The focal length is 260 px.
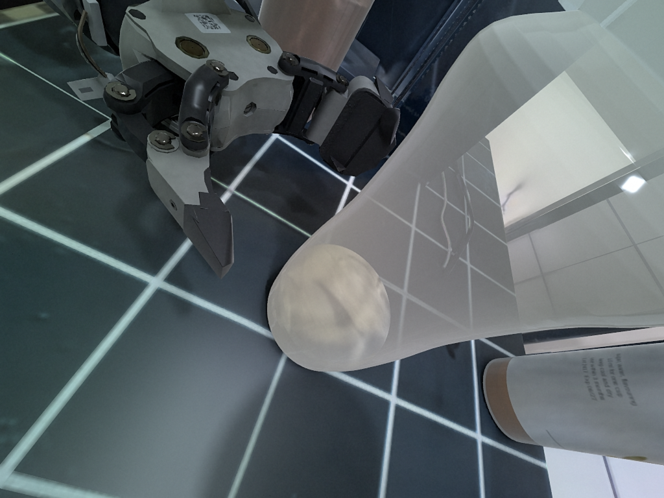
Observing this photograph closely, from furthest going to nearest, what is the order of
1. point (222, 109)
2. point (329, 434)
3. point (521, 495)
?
point (521, 495) → point (329, 434) → point (222, 109)

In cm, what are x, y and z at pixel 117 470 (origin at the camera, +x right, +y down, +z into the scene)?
(-10.4, 10.7, 12.4)

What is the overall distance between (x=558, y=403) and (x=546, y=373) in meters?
0.023

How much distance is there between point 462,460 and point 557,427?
0.265ft

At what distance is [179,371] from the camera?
0.500ft

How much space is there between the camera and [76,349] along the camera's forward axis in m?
0.136

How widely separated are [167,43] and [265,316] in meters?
0.160

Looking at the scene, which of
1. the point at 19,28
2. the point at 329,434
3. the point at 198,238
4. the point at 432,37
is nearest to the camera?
the point at 198,238

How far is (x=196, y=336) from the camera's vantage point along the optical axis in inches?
6.46

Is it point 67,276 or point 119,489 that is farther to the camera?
point 67,276

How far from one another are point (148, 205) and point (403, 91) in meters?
0.346

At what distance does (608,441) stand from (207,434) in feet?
0.899

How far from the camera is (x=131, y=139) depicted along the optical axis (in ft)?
0.324

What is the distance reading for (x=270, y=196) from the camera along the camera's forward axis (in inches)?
9.50

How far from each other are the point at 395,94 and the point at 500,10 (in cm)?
17.4

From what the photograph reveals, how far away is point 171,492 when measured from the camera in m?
0.130

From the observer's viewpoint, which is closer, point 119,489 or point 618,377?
point 119,489

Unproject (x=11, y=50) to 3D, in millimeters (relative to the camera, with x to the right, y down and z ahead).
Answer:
(-234, -145, 187)

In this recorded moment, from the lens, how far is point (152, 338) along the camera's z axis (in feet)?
0.502

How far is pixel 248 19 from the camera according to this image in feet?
0.464

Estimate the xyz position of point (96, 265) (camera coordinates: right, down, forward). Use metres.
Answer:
(-0.143, 0.010, 0.156)

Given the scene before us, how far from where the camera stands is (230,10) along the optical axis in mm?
137

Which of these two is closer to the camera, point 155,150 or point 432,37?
point 155,150
